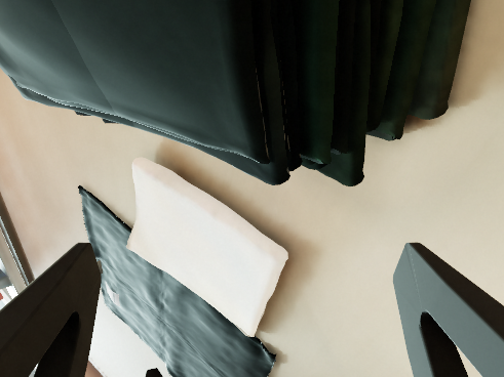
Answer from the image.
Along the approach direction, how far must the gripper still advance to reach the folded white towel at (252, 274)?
142 mm
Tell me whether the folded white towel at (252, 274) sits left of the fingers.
no
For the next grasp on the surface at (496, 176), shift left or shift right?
right
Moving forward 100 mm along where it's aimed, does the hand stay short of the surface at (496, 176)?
no
